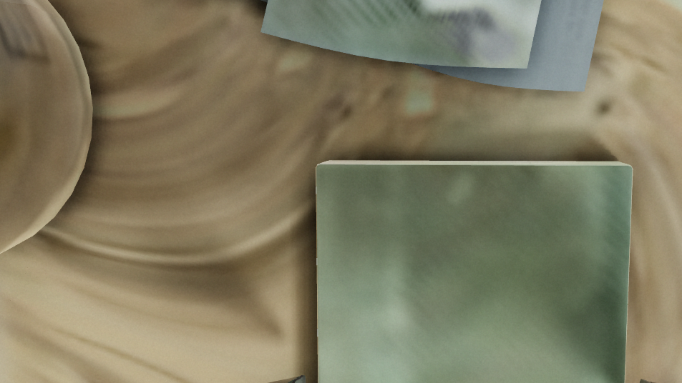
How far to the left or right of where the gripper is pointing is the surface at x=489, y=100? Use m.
right: 0.005
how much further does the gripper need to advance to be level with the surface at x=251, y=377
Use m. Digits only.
0.013
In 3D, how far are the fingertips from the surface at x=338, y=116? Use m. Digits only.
0.081
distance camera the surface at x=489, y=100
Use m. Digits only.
0.235
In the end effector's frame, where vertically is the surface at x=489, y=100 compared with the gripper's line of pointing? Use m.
up: 0.075
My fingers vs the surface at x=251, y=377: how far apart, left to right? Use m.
left: 0.062
